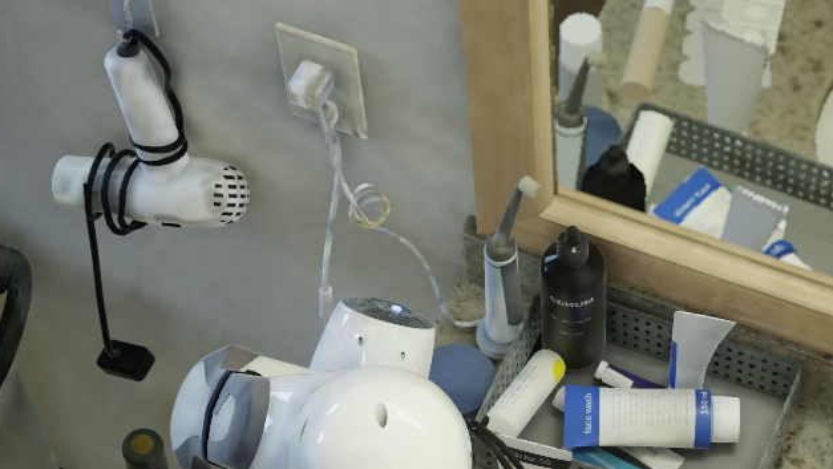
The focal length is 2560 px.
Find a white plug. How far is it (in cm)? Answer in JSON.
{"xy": [312, 77], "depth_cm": 202.9}
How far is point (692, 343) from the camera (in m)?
2.036
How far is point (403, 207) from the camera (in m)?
2.176
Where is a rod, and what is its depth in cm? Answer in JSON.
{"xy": [146, 443], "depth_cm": 263.6}
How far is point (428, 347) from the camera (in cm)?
182.8
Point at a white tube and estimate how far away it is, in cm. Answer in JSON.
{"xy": [626, 416], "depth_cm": 206.4}
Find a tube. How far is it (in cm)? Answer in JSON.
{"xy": [687, 338], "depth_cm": 203.1}
